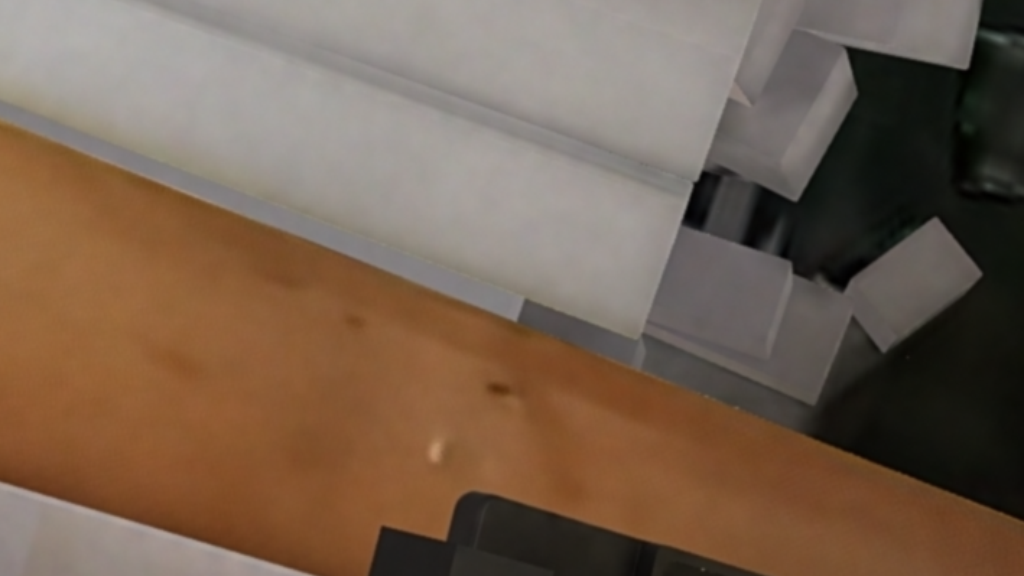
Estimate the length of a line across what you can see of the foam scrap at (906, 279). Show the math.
Physical size ≈ 5.3 cm
Opposite edges: (886, 252), (934, 316)
Size in pixels = √((934 - 886)² + (316 - 252)²) = 80 px
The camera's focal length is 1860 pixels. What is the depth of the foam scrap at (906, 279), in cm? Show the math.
Depth = focal length · physical size / size in pixels = 1860 · 5.3 / 80 = 123.2 cm
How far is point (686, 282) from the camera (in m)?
1.153
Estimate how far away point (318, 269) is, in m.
0.654
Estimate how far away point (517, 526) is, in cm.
42.8
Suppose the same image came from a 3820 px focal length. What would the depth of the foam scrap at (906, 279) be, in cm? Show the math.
Depth = focal length · physical size / size in pixels = 3820 · 5.3 / 80 = 253.1 cm
